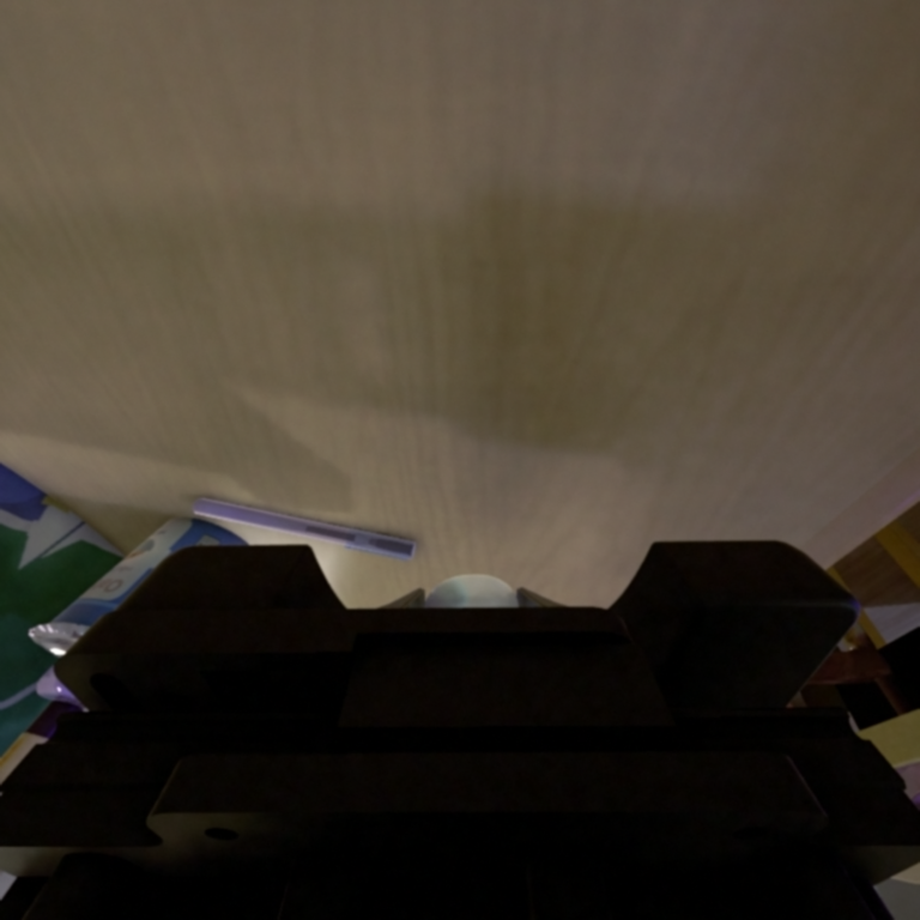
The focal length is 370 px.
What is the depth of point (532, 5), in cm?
8.4
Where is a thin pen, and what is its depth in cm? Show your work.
Location: (223, 512)
Edge pixels: (192, 504), (346, 536)
Size in pixels = √((346 - 192)² + (536 - 504)²) = 157 px
Physical size ≈ 9.8 cm
Depth = focal length · physical size / size in pixels = 370 · 9.8 / 157 = 23.1 cm
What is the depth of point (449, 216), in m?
0.113
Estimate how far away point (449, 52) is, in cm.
9.1
